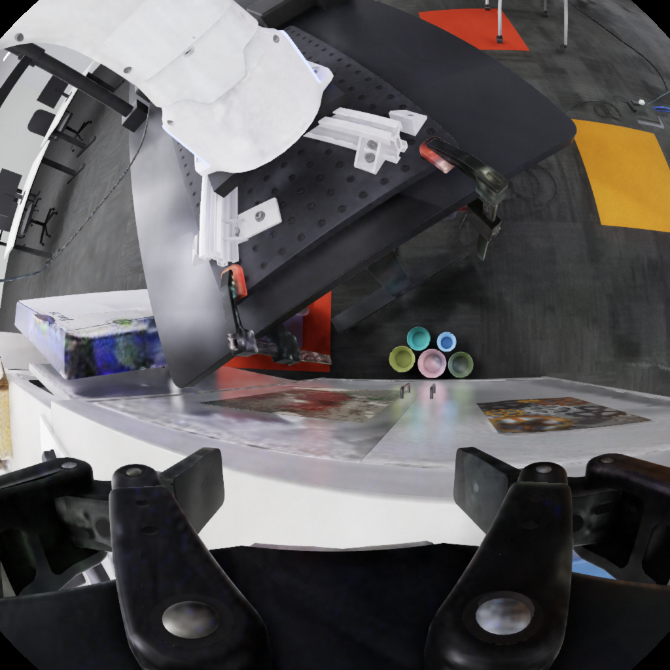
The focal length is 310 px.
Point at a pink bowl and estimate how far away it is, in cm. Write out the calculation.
Position in the image: (435, 362)
Opposite edges: (431, 348), (431, 378)
Apparent size = 378 - 348 = 30 px
Real size ≈ 10.9 cm
Distance = focal length × real size / apparent size = 310 × 10.9 / 30 = 112.6 cm
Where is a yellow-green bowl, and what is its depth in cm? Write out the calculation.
Position in the image: (405, 361)
Opposite edges: (402, 346), (402, 372)
Apparent size = 372 - 346 = 26 px
Real size ≈ 9.9 cm
Distance = focal length × real size / apparent size = 310 × 9.9 / 26 = 118.0 cm
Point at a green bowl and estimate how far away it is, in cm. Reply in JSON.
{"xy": [465, 364], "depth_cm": 108.9}
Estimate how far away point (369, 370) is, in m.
1.228
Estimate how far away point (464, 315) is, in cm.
110.7
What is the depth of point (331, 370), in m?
1.286
